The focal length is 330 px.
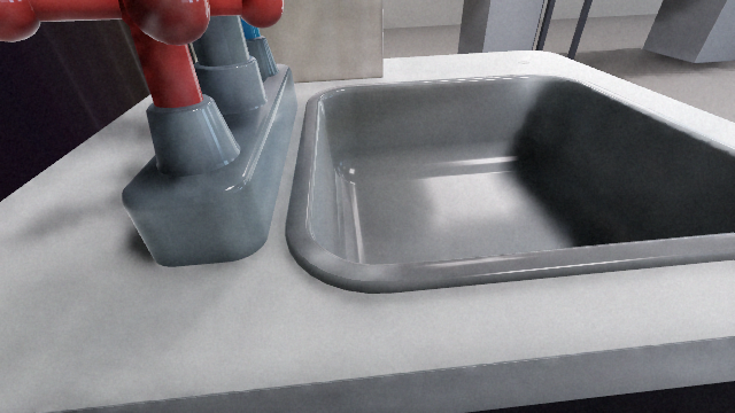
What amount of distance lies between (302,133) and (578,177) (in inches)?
6.48

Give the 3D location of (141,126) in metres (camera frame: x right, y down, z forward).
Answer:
(-0.118, -0.042, 0.171)

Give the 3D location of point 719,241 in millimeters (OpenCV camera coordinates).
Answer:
(91, 9, 85)

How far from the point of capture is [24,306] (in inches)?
3.13

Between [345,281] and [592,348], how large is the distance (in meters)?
0.054

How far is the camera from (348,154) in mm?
224

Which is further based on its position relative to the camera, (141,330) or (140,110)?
(140,110)

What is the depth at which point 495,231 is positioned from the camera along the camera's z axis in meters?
0.178

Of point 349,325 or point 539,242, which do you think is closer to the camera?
point 349,325

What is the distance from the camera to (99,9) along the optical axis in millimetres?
66

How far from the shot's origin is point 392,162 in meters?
0.229

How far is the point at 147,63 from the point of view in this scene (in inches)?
2.91

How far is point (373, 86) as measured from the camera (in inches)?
8.04

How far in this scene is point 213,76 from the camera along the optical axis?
11.2 cm

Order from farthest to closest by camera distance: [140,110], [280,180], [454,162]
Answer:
1. [454,162]
2. [140,110]
3. [280,180]

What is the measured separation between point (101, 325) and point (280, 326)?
0.136 feet

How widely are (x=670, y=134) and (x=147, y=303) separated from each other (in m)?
0.204
